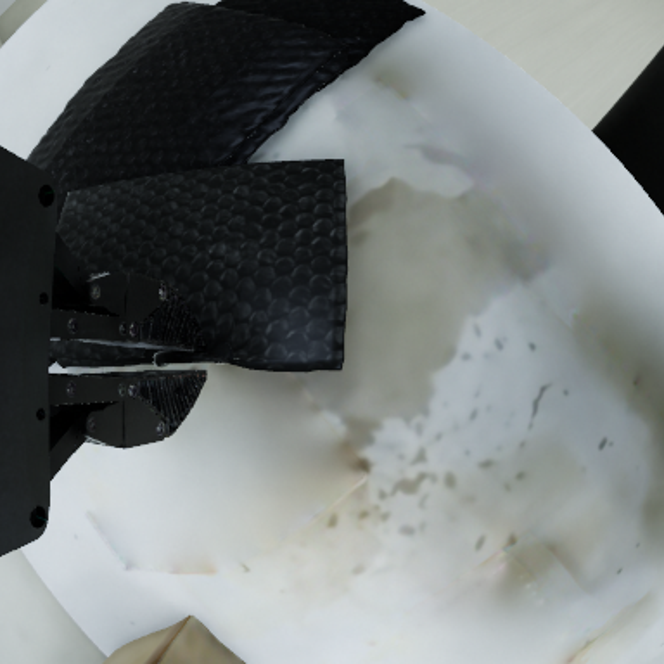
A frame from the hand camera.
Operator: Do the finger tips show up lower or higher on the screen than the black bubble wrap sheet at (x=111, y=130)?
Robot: Lower
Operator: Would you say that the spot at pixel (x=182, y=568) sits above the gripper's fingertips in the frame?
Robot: No
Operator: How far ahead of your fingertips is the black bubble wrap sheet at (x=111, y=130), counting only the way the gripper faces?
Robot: 34 millimetres
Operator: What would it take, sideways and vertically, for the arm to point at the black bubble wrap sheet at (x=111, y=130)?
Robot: Left 103 millimetres / up 180 millimetres
